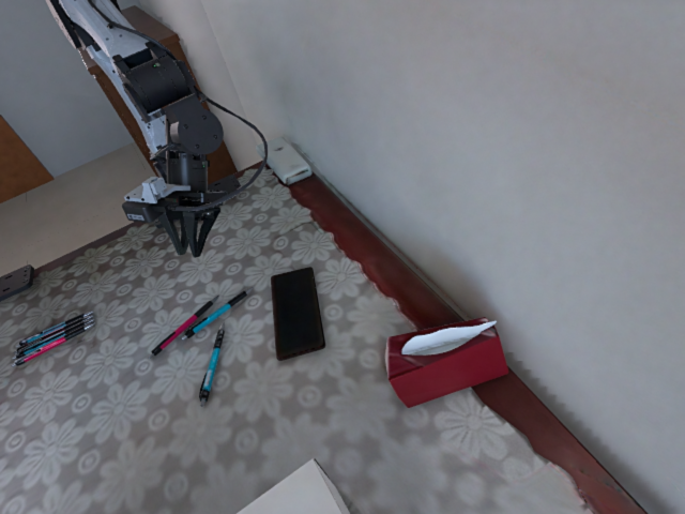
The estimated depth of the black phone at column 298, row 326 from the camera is 24.7 in.
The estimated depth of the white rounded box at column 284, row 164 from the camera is 36.6 in.
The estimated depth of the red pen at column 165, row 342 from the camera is 25.7 in.
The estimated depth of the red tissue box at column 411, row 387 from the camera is 19.1 in.
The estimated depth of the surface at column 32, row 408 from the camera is 24.8 in.
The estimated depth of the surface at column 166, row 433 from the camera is 21.9 in.
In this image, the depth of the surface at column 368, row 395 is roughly 21.1 in.
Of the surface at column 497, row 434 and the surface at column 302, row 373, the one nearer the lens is the surface at column 497, row 434.
